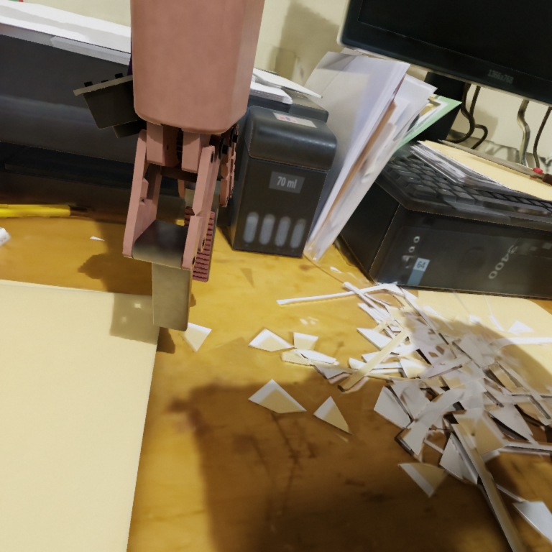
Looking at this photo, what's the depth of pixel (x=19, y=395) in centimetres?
Its depth is about 18.3 centimetres.

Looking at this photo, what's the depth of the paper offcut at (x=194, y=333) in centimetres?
Its depth is about 26.2 centimetres.

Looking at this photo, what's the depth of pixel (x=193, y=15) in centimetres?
Its depth is about 11.5 centimetres.

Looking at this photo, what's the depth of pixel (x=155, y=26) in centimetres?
Its depth is about 11.7 centimetres.

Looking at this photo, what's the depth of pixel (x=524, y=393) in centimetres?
Its depth is about 27.5 centimetres.

